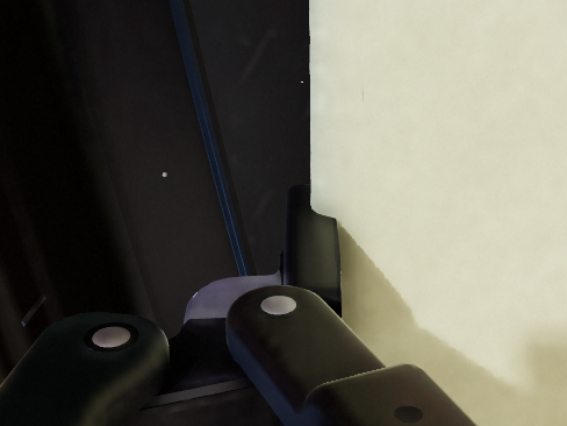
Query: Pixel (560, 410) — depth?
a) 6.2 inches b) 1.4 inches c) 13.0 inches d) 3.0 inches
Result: a)
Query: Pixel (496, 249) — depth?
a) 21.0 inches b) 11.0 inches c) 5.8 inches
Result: c)
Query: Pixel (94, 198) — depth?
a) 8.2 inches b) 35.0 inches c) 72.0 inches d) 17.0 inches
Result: a)
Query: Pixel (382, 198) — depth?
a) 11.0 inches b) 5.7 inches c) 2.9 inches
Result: b)
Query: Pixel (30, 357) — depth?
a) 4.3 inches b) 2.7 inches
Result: a)
